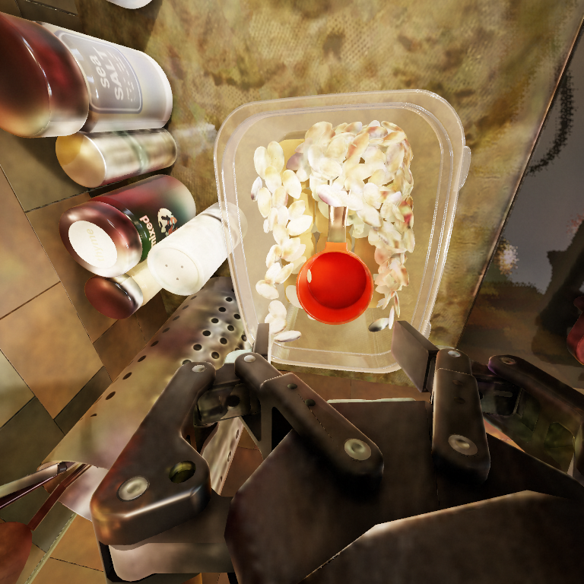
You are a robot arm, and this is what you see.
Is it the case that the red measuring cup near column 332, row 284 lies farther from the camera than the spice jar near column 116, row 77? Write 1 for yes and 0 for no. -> 1
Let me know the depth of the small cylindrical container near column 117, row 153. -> 0.169 m
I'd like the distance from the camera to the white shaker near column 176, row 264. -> 0.177 m
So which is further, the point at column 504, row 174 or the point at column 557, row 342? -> The point at column 557, row 342
